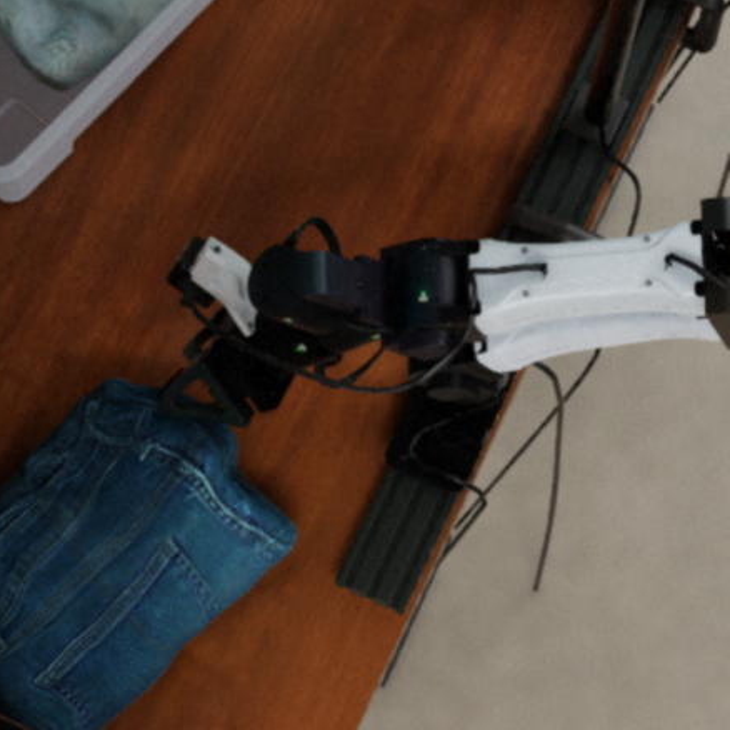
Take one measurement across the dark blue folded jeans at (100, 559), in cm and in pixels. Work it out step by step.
Real span ≈ 19.5 cm
Edges: (16, 472), (183, 645)
Span in pixels = √((183 - 16)² + (645 - 472)²) = 240 px
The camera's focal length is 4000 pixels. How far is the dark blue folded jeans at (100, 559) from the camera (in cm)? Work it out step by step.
Depth = focal length × real span / span in pixels = 4000 × 19.5 / 240 = 325.0 cm
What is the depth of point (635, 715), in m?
3.92
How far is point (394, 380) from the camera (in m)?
3.27
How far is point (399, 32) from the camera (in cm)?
336.4
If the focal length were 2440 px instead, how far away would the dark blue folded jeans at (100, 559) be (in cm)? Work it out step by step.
Depth = focal length × real span / span in pixels = 2440 × 19.5 / 240 = 198.2 cm
